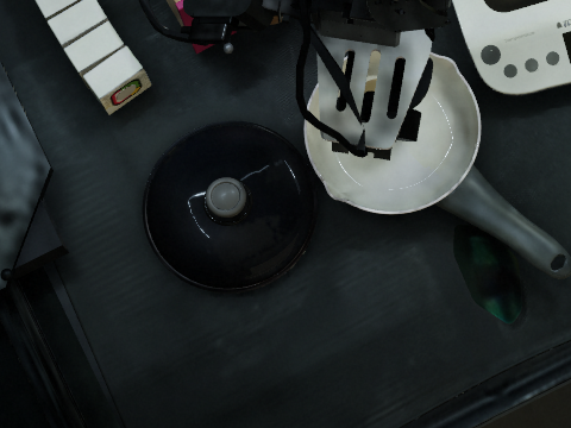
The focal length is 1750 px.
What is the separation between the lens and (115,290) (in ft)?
3.85

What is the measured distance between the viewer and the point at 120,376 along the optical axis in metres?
1.16

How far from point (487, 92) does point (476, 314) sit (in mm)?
153

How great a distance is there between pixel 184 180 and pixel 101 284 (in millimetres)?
90

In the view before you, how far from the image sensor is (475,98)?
1.15 metres

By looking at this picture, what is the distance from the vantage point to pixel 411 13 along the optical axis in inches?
36.44

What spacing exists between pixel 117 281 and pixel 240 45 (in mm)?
184

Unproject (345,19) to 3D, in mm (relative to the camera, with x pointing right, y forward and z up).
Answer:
(33, 976, 108)

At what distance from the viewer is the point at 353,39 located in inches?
39.61

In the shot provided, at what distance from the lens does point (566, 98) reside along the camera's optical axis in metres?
1.18

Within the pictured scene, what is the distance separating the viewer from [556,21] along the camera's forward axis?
1.16 metres

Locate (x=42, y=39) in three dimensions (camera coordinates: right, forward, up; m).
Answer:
(-0.169, 1.221, 0.121)

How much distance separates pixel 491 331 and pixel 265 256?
0.513 feet

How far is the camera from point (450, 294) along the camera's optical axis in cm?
115.5
